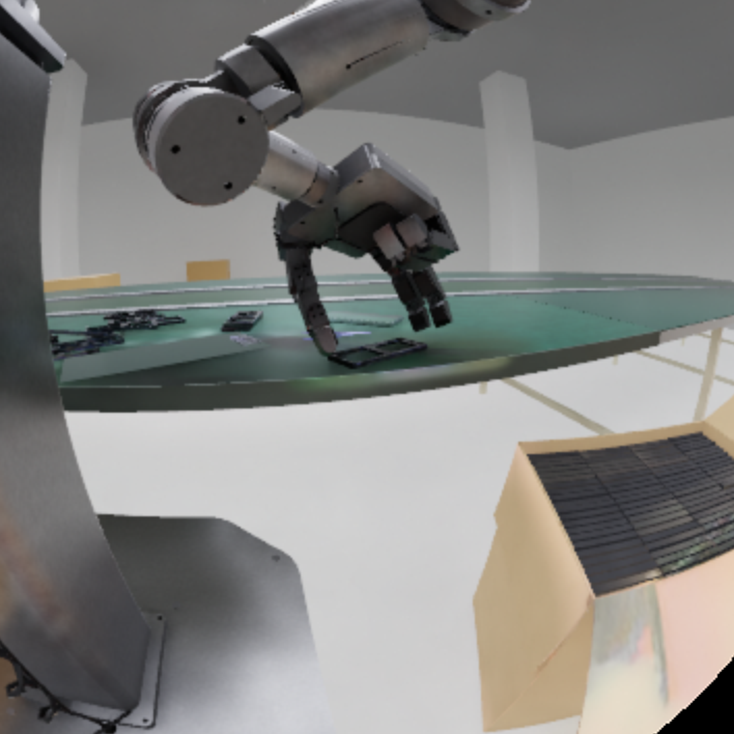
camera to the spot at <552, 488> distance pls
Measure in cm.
The spot at <552, 488> sits about 58.9 centimetres away.
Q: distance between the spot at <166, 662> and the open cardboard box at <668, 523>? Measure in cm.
The distance is about 73.8 centimetres.
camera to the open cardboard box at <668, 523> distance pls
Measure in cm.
43.4 centimetres.
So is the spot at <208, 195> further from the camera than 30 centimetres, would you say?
No
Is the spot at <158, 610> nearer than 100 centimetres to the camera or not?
Yes
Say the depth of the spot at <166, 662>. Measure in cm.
About 31.1 centimetres.
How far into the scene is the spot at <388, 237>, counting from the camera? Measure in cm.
The camera is 35.8 centimetres from the spot at <388, 237>.
